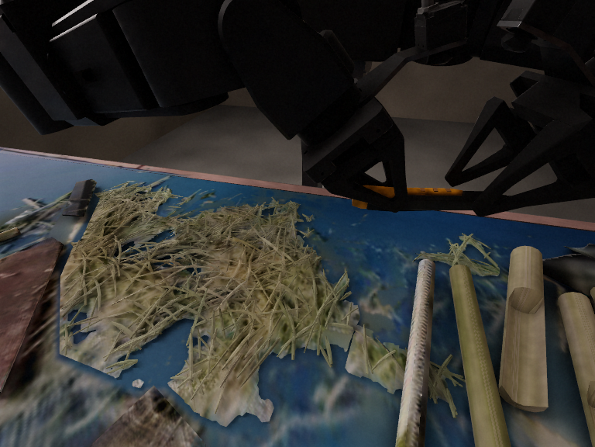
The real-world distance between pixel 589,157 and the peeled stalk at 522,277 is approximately 15.1 centimeters.
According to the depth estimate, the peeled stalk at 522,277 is 30.1 centimeters from the camera.
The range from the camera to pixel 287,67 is 17.4 centimeters.
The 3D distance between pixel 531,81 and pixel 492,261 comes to 20.4 centimeters.
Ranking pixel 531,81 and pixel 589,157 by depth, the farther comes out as pixel 531,81.
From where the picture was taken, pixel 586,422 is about 21.7 centimeters away.
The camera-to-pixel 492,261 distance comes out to 35.5 centimeters.
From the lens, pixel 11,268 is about 34.2 centimeters away.
